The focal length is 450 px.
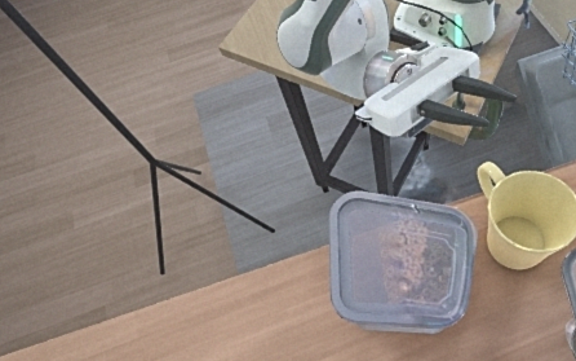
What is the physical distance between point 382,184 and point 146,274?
95.5 cm

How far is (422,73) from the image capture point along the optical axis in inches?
26.37

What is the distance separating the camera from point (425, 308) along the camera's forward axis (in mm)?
466

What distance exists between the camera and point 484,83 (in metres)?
0.606

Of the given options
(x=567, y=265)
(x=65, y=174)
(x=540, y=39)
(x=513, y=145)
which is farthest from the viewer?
(x=65, y=174)

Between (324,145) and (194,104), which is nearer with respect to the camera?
(324,145)

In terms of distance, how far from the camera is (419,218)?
1.709 feet

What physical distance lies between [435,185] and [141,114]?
4.427ft

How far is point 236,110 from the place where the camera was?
2.070 meters

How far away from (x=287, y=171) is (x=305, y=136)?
1.416 ft

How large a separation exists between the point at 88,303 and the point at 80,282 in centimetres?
9.5

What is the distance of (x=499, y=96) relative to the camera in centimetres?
58.2

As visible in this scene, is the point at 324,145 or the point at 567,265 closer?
the point at 567,265

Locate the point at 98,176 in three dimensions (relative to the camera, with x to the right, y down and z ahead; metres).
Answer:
(-0.770, -0.008, 2.057)

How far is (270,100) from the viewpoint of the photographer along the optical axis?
2.057 m

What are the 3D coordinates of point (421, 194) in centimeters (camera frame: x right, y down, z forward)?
(51.1, 5.4, 165.1)

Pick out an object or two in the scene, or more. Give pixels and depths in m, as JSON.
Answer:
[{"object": "yellow mug", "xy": [546, 216], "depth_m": 0.548}]

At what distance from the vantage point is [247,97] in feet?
6.874
